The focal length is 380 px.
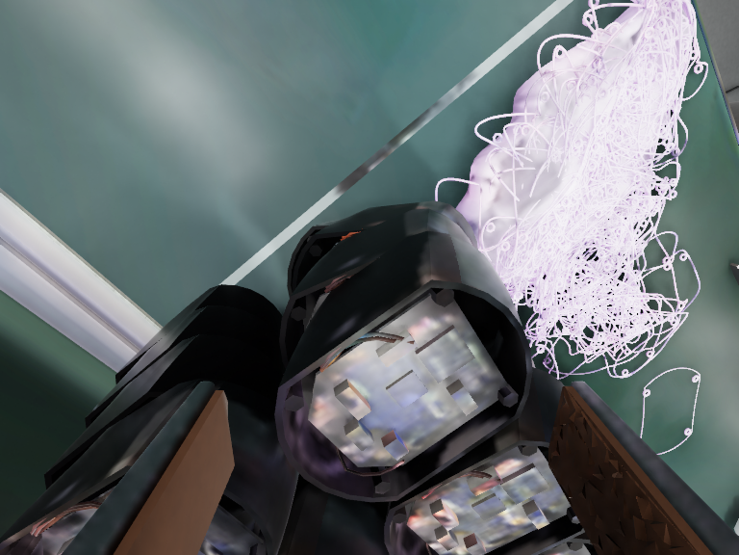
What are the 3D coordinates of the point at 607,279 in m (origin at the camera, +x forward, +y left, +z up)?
(0.262, -0.163, -0.002)

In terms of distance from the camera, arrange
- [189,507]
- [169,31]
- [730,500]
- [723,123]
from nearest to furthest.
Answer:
[189,507], [169,31], [723,123], [730,500]

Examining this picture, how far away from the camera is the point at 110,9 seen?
6.99 inches

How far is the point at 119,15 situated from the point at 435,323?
0.202m

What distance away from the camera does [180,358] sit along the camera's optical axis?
152 millimetres

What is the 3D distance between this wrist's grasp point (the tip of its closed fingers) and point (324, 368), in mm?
24

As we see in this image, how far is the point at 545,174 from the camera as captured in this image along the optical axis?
0.198 meters

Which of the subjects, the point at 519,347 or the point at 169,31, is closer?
the point at 519,347

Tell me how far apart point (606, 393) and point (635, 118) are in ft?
0.693

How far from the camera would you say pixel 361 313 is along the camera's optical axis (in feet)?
0.361

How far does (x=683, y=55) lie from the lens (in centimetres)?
22.2

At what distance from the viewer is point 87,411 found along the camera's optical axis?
9.53 inches

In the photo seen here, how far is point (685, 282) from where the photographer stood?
290 millimetres

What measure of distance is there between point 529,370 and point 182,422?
10.0 centimetres

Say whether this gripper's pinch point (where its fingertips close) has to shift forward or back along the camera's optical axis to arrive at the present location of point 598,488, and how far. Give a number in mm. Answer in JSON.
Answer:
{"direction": "back", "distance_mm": 19}

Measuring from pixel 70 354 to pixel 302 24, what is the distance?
0.227m

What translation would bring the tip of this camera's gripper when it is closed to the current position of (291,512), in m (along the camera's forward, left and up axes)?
(0.045, 0.036, -0.050)

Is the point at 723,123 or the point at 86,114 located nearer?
the point at 86,114

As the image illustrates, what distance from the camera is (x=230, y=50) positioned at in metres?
0.191

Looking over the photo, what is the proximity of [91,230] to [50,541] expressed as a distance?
14.7 cm

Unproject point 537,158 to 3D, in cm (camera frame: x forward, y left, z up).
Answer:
(19.7, -8.6, 6.1)

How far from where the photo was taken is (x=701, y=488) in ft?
1.239

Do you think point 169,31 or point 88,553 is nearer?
point 88,553

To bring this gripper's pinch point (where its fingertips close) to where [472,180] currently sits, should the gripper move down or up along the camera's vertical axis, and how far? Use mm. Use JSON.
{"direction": "up", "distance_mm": 94}

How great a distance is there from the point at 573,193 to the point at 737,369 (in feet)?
0.903

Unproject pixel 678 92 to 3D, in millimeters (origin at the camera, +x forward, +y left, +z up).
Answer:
(240, -193, 115)

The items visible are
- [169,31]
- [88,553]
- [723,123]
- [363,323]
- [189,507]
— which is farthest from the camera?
[723,123]
